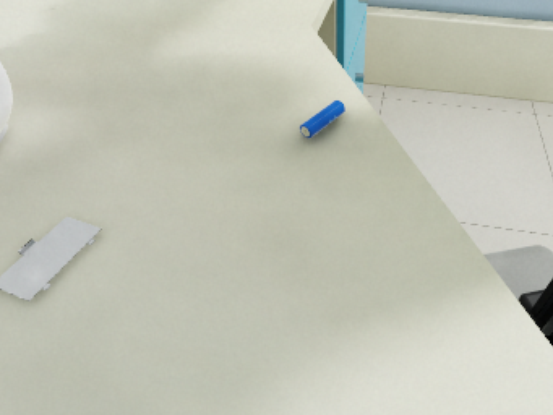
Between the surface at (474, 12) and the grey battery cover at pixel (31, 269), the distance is 157cm.
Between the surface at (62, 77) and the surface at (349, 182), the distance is 34cm.
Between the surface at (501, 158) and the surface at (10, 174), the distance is 139cm.
